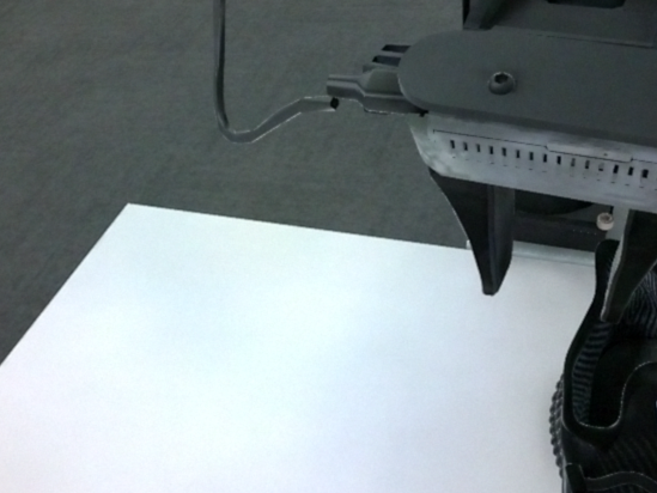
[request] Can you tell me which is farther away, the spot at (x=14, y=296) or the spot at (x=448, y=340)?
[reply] the spot at (x=14, y=296)
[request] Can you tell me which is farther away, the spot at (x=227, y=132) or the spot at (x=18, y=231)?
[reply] the spot at (x=18, y=231)
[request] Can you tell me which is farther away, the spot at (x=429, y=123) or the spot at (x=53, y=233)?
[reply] the spot at (x=53, y=233)
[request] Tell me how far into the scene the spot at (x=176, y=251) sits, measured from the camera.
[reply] 52.7 cm
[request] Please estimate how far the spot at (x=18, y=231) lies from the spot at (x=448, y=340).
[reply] 160.6 cm
